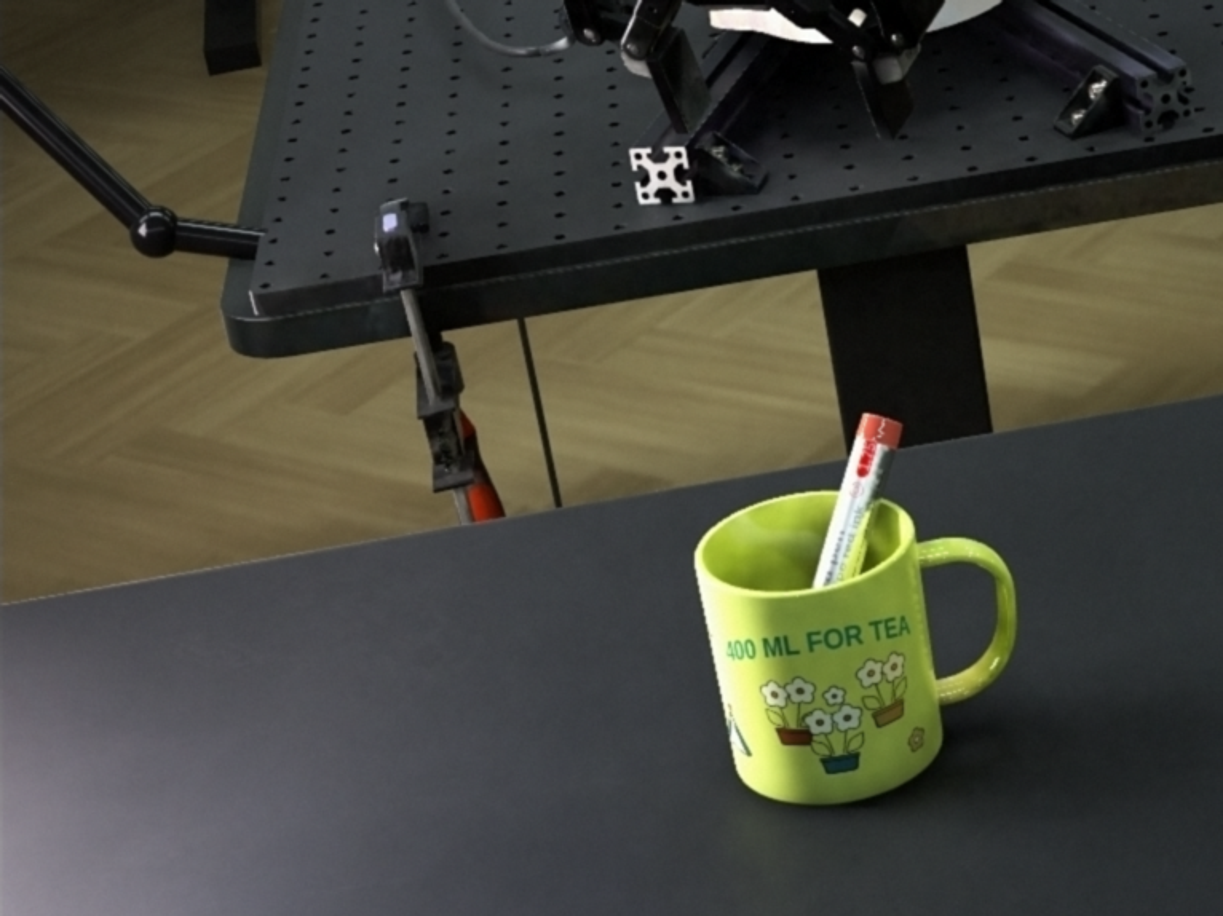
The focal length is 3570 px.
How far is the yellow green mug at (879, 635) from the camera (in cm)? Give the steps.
Real span ≈ 12.0 cm
Edges: (717, 669), (1015, 608)
Span in pixels = sqrt((1015 - 717)^2 + (669 - 608)^2) = 304 px
Depth = focal length * real span / span in pixels = 3570 * 12.0 / 304 = 140.9 cm
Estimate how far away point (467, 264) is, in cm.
179.0
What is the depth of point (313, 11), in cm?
218.8
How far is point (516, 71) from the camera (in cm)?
203.4
